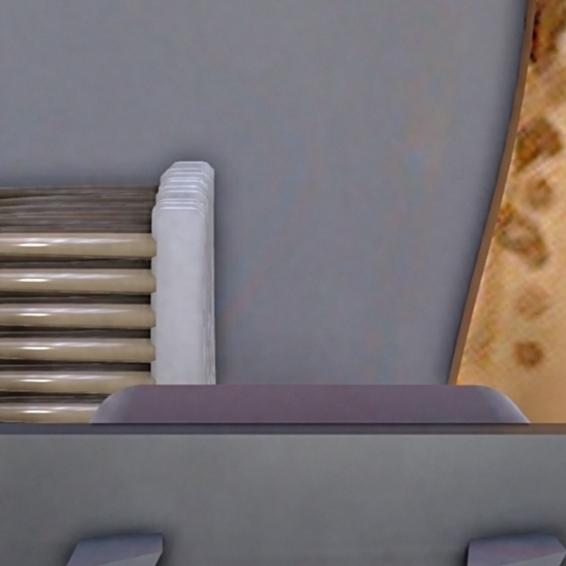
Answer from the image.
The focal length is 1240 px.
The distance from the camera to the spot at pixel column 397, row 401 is 6.4 centimetres.
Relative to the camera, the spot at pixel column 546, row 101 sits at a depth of 21.0 centimetres.
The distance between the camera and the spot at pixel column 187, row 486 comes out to 5.1 centimetres.
